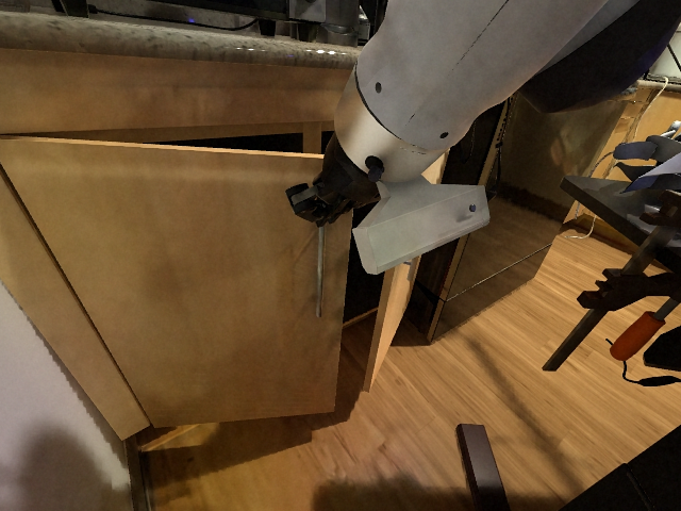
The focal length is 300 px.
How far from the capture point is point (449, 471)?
763 millimetres

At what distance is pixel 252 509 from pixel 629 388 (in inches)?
48.34

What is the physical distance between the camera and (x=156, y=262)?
1.518ft

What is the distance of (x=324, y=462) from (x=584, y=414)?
0.813 metres

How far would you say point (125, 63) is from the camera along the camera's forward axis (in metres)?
0.379

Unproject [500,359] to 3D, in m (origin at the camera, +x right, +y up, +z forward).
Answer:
(0.578, -0.372, 1.049)

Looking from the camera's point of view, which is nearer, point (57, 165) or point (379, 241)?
point (379, 241)

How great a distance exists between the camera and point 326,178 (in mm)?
281

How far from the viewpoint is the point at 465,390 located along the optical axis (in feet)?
3.107

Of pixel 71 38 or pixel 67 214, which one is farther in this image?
pixel 67 214

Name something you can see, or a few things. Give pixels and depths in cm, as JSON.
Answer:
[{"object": "stove drawer", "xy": [461, 311], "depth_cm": 108.3}, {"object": "wooden cabinet door", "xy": [161, 285], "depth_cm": 48.8}]

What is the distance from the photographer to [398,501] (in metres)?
0.709

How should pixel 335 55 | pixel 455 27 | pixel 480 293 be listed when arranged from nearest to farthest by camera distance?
1. pixel 455 27
2. pixel 335 55
3. pixel 480 293

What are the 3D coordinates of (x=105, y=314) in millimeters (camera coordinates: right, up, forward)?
(-369, -94, 512)

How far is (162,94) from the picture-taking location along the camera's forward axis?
0.412 meters

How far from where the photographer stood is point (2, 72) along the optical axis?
33.6cm

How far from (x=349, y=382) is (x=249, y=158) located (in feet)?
2.567

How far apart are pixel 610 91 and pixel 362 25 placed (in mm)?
862
